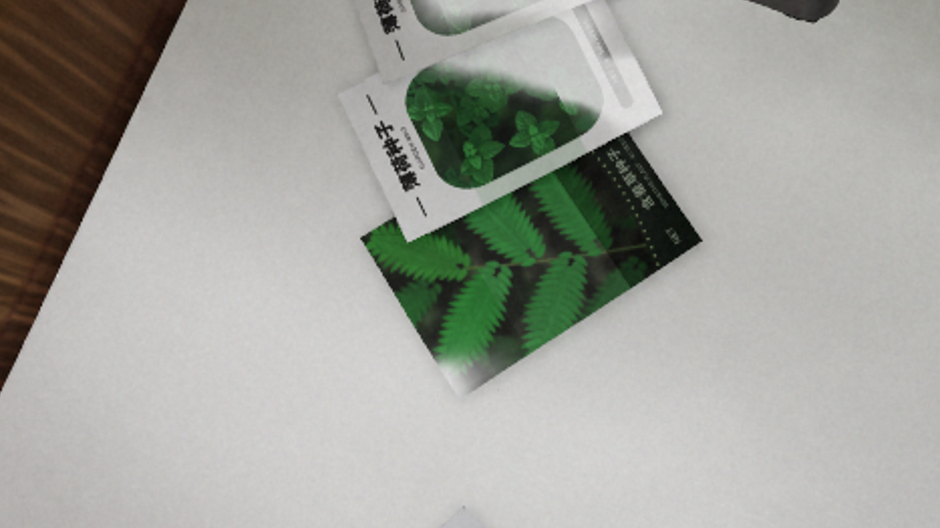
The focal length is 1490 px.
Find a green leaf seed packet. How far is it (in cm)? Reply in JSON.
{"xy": [624, 230], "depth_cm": 90.0}
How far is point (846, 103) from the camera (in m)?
0.896
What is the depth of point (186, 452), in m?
0.923
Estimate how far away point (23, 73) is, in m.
0.833
